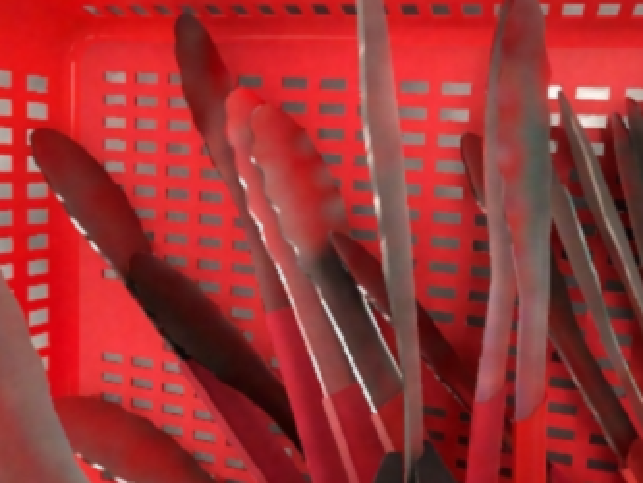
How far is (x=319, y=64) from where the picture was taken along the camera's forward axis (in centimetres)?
21.8

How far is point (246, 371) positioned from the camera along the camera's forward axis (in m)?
0.220

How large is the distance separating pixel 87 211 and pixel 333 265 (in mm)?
106

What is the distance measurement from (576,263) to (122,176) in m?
0.196

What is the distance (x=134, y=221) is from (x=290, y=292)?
0.092 m

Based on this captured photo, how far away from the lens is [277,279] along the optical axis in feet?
0.677

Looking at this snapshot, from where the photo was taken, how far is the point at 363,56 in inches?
3.19

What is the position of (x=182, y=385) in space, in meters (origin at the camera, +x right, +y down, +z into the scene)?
(-0.061, 0.064, 0.260)

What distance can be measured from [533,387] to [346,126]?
119mm

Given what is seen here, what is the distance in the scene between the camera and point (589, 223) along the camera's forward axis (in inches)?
7.40

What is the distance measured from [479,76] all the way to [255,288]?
12.6cm

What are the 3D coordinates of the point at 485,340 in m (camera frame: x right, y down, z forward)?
(0.047, 0.028, 0.152)

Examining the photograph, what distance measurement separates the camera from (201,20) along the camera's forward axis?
0.226 m

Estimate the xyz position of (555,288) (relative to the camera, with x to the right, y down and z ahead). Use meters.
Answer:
(0.084, 0.017, 0.187)

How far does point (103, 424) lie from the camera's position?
262 millimetres

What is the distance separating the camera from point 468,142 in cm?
18.4

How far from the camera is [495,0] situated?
0.563 ft
